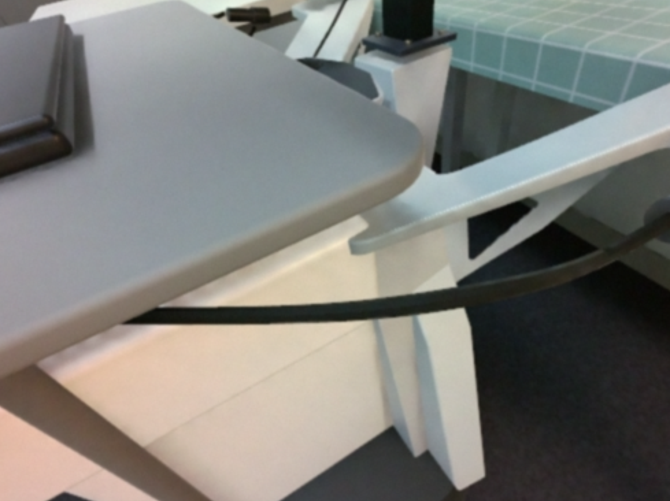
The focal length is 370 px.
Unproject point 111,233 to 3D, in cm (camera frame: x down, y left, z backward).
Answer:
(-0.5, 7.1, -11.9)

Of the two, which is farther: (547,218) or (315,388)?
(315,388)

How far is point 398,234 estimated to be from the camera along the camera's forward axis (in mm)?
285

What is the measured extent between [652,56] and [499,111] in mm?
879

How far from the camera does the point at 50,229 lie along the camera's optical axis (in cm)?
12.5

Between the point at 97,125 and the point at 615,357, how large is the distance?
1089mm

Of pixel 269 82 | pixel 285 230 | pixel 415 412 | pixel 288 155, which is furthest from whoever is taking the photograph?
pixel 415 412

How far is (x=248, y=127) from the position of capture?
0.162 m

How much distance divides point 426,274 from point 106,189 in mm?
325

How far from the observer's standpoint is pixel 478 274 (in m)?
1.115

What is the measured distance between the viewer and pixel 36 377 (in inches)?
8.79

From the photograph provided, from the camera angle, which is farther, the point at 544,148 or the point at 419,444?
the point at 419,444

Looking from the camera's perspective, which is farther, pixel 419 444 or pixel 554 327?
pixel 554 327

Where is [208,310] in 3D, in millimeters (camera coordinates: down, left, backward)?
(20, 41, -123)

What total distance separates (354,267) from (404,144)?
19.8 centimetres

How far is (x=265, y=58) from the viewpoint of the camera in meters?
0.235

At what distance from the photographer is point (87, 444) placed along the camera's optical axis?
26.3cm

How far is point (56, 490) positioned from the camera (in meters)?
0.302

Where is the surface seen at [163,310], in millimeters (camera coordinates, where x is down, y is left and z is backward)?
(20, 57, -124)

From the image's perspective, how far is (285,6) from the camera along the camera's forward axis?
79.3cm

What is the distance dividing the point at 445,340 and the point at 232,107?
13.51 inches

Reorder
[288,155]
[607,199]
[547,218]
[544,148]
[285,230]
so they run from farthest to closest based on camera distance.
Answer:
[607,199]
[547,218]
[544,148]
[288,155]
[285,230]

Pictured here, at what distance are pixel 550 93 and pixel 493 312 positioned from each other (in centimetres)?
73.4
